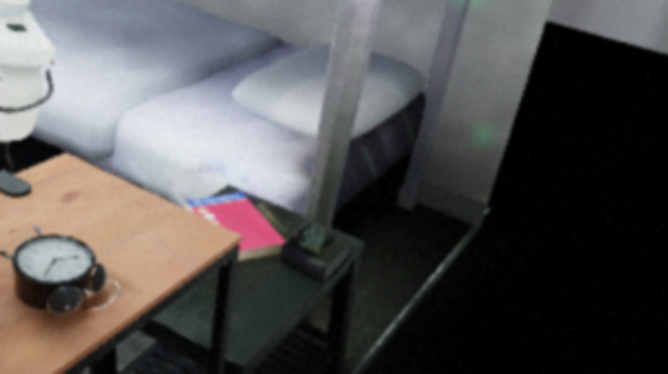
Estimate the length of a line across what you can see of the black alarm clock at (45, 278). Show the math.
Physical span: about 10.0 cm
Edges: (15, 295), (93, 253)
Span in pixels = sqrt((93 - 15)^2 + (295 - 253)^2) = 89 px
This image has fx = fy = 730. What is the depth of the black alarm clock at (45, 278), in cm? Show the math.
Distance from the camera = focal length * physical span / span in pixels = 730 * 10.0 / 89 = 82.0 cm
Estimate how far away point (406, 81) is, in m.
2.255
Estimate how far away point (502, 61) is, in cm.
243.5
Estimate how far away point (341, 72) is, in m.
1.507
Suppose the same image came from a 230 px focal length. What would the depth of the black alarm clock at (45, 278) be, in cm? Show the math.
Distance from the camera = focal length * physical span / span in pixels = 230 * 10.0 / 89 = 25.8 cm
